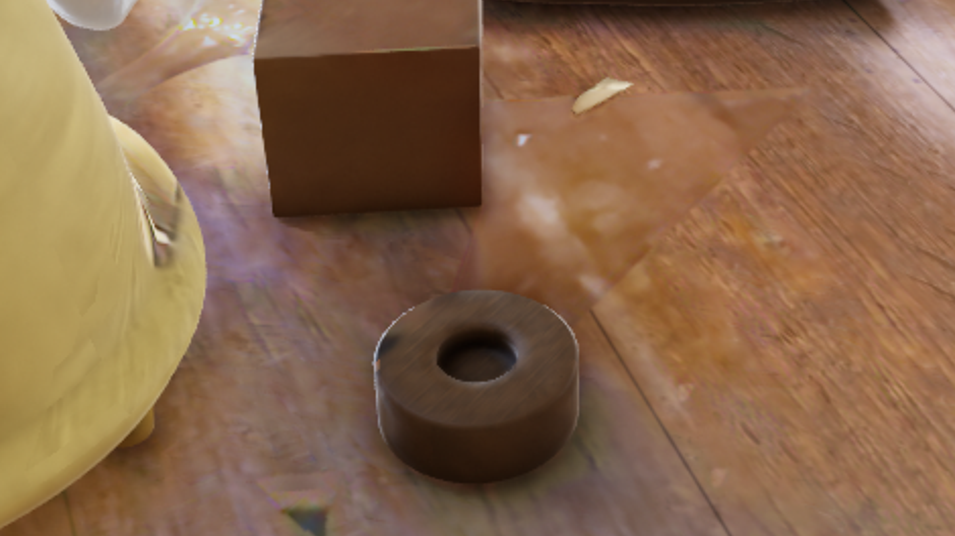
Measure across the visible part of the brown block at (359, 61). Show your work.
True size ≈ 8.6 cm
Edges: (252, 65), (483, 58)
Size in the image = √((483 - 252)² + (65 - 58)²) = 231 px
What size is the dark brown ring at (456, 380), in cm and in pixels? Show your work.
True size ≈ 6.8 cm
Edges: (375, 386), (578, 386)
Size in the image = 578 - 375 = 203 px
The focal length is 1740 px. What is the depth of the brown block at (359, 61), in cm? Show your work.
Depth = focal length · true size / size in the image = 1740 · 8.6 / 231 = 64.8 cm
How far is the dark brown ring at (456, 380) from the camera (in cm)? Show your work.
Depth = focal length · true size / size in the image = 1740 · 6.8 / 203 = 58.3 cm
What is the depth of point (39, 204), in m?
0.548
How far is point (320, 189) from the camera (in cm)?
68.8
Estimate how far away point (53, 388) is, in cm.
55.9
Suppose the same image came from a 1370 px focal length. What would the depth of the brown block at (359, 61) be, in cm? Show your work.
Depth = focal length · true size / size in the image = 1370 · 8.6 / 231 = 51.0 cm
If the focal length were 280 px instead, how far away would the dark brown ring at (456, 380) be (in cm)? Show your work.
Depth = focal length · true size / size in the image = 280 · 6.8 / 203 = 9.4 cm
